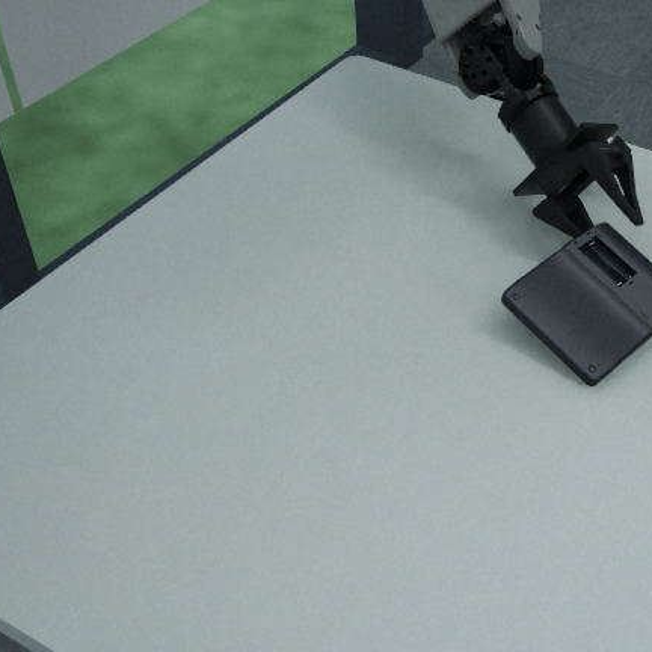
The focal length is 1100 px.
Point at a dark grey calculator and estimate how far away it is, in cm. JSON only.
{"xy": [596, 304], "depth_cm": 100.1}
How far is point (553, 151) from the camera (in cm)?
104.6
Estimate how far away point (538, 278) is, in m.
1.002
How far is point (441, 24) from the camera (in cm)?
111.5
